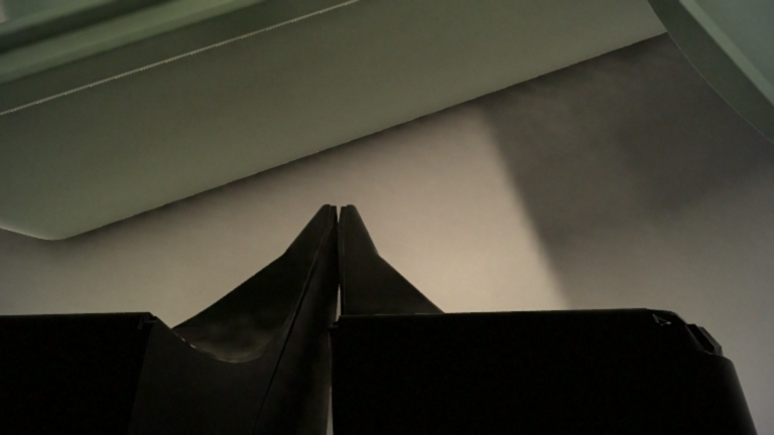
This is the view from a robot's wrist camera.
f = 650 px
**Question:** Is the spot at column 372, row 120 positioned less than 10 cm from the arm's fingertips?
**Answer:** yep

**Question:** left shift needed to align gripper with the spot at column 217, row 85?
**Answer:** yep

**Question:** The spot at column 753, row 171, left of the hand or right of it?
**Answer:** right

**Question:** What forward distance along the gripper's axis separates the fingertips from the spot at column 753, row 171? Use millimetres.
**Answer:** about 40 mm

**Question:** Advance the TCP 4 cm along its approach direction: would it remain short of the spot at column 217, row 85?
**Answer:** nope

